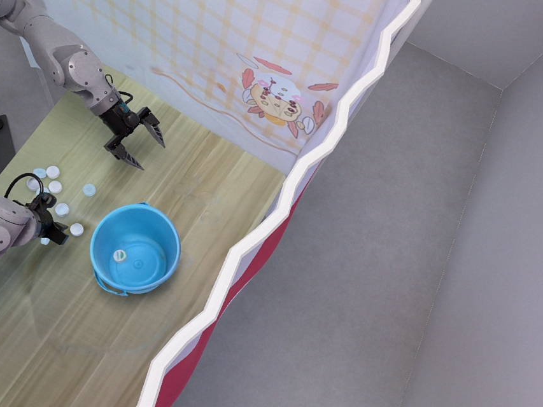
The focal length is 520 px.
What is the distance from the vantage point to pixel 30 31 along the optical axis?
3.819 feet

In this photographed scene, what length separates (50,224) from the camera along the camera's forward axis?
1.09m

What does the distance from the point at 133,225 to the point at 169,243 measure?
4.02 inches

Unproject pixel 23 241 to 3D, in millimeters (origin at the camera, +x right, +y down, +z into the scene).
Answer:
(-492, 76, 1004)

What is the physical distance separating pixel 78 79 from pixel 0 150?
1.13 m

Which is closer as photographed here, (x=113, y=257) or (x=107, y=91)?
(x=107, y=91)

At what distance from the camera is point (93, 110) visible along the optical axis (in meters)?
1.15

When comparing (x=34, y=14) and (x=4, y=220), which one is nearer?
(x=4, y=220)

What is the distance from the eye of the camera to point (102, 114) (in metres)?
1.16

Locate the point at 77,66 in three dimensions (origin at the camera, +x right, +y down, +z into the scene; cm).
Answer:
(-41.5, -29.0, 108.3)

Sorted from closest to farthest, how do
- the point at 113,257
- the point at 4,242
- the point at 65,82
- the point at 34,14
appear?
the point at 4,242 → the point at 65,82 → the point at 34,14 → the point at 113,257

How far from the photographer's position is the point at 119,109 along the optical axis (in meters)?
1.16

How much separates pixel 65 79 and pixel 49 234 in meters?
0.34

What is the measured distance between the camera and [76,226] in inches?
52.98

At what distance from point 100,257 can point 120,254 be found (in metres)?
0.10

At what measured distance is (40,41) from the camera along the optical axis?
112.6 centimetres

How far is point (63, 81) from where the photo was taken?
3.609ft
